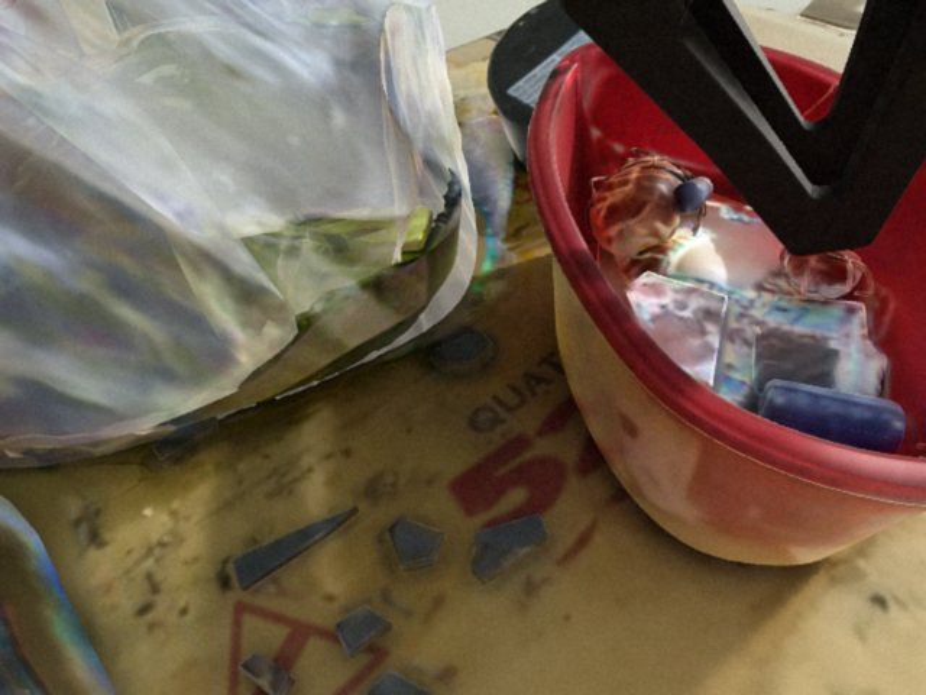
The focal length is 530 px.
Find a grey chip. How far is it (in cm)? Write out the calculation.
Location: (495, 550)
Edge pixels: (470, 565), (541, 518)
Span in pixels = sqrt((541 - 470)^2 + (565 - 518)^2) = 85 px
Real span: about 2.7 cm
Distance from the camera = focal length * real span / span in pixels = 530 * 2.7 / 85 = 16.8 cm
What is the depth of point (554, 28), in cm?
31.1
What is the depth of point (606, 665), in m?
0.146
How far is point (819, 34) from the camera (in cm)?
47.6
